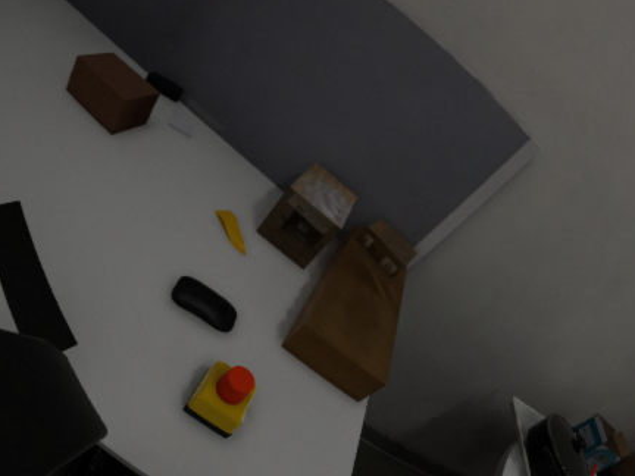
So how far away from us is the long cardboard box at (337, 341) in this picture? Give it in cm. A rough figure will do. Spell it out. Answer: fifty-eight centimetres
How much more remote from the camera is the spot at pixel (196, 35) than the spot at pixel (621, 11)? Give it in cm. A rough figure will do. Spell it out. Answer: thirty-three centimetres
Distance of the glass pot lid at (578, 472) from the lens? Give it in cm. A rough figure will do. Spell it out. Answer: sixty-four centimetres
